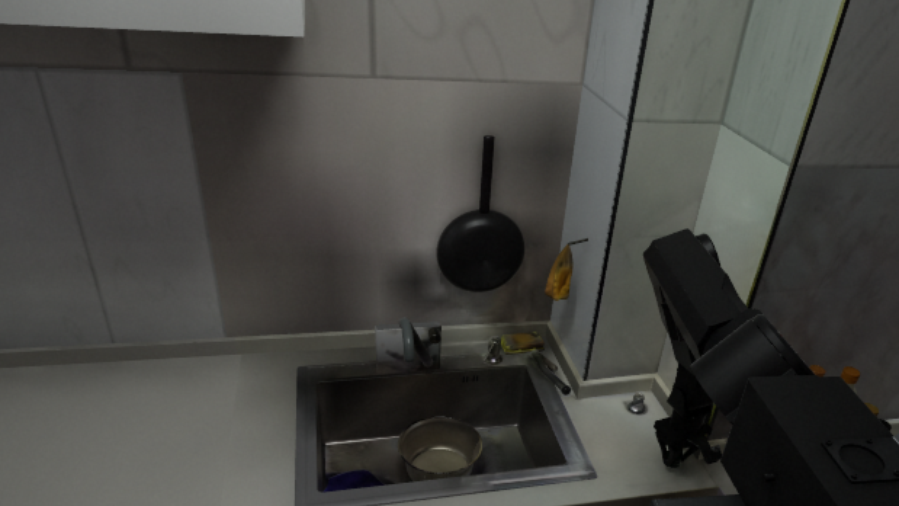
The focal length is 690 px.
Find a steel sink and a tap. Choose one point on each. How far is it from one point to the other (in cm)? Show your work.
Steel sink: pixel (516, 441), depth ≈ 175.4 cm
Tap: pixel (395, 354), depth ≈ 160.8 cm
Difference in the image plane ≈ 35.9 cm
Depth difference = 175.4 - 160.8 = 14.6 cm
Total distance = sqrt(difference in the image plane^2 + depth difference^2) = sqrt(35.9^2 + 14.6^2) = 38.8 cm
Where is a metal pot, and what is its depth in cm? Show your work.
Position in the image: (424, 455)
Edge pixels: (397, 451), (482, 442)
Apparent span = sqrt((482 - 397)^2 + (451 - 442)^2) = 85 px
True span ≈ 19.6 cm
Distance = focal length * true span / apparent span = 690 * 19.6 / 85 = 159.1 cm
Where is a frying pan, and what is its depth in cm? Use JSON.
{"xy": [493, 246], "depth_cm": 159.2}
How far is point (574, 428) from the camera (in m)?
1.523
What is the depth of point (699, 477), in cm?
143.3
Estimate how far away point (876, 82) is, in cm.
108.8
